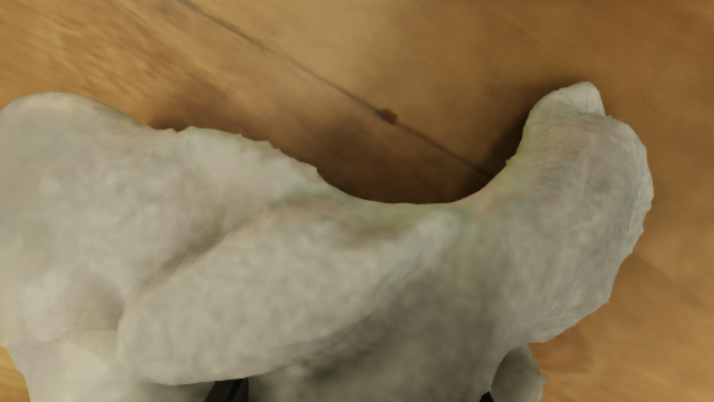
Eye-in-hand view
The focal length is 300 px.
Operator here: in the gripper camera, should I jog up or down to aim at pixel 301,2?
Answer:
Up
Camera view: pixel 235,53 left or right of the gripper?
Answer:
Left
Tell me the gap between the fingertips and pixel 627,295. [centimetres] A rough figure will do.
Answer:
12 centimeters
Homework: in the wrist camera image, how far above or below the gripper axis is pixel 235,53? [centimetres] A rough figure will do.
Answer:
Up 10 centimeters
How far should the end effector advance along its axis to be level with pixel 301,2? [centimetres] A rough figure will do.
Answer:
3 centimeters
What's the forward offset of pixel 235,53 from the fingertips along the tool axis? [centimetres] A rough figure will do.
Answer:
3 centimeters
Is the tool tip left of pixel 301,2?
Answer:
No
